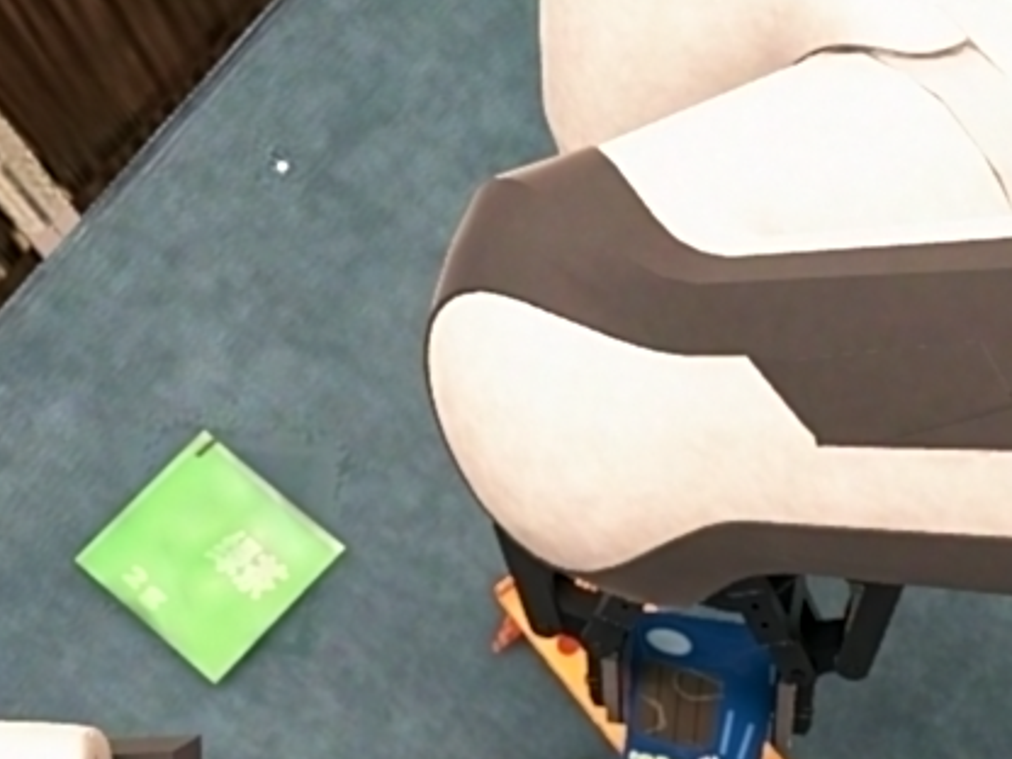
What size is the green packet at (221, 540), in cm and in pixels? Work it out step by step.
True size ≈ 8.5 cm
Edges: (146, 620), (272, 488)
Size in the image = √((272 - 146)² + (620 - 488)²) = 182 px
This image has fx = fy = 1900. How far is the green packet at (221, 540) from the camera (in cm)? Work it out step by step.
Depth = focal length · true size / size in the image = 1900 · 8.5 / 182 = 88.7 cm
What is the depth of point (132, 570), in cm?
90.1
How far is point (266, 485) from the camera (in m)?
0.919
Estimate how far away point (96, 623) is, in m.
0.899
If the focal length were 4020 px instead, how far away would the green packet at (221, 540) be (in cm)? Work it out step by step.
Depth = focal length · true size / size in the image = 4020 · 8.5 / 182 = 187.7 cm
